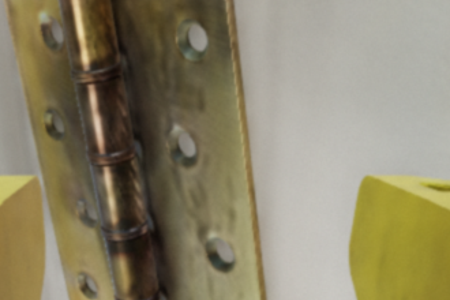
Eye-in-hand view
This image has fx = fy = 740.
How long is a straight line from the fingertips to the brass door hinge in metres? 0.084 metres
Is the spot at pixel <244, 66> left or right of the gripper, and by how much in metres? 0.013 metres right
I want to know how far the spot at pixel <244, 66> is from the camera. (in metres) 0.150 metres
